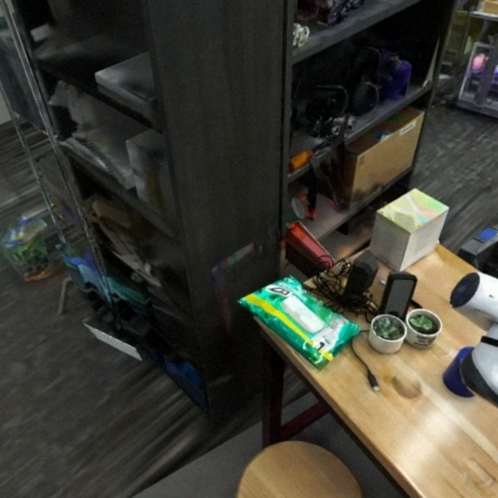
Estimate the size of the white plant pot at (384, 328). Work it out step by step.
Actual size: about 9.4 cm
Edges: (381, 351), (393, 315)
Size in the image = sqrt((393 - 381)^2 + (351 - 315)^2) = 38 px
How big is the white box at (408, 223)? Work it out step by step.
Actual size: about 22.1 cm
Edges: (386, 264), (425, 194)
Size in the image = sqrt((425 - 386)^2 + (264 - 194)^2) = 80 px
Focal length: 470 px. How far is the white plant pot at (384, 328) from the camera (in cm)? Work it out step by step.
Distance from the camera = focal length * actual size / size in the image = 470 * 9.4 / 38 = 116.3 cm
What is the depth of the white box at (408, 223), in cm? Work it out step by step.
Distance from the camera = focal length * actual size / size in the image = 470 * 22.1 / 80 = 129.8 cm
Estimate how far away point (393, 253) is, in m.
1.315
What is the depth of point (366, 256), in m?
1.161
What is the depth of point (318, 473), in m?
1.269
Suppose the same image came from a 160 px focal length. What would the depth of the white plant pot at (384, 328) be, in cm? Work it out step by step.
Distance from the camera = focal length * actual size / size in the image = 160 * 9.4 / 38 = 39.6 cm
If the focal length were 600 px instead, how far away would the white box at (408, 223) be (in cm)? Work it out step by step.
Distance from the camera = focal length * actual size / size in the image = 600 * 22.1 / 80 = 165.8 cm
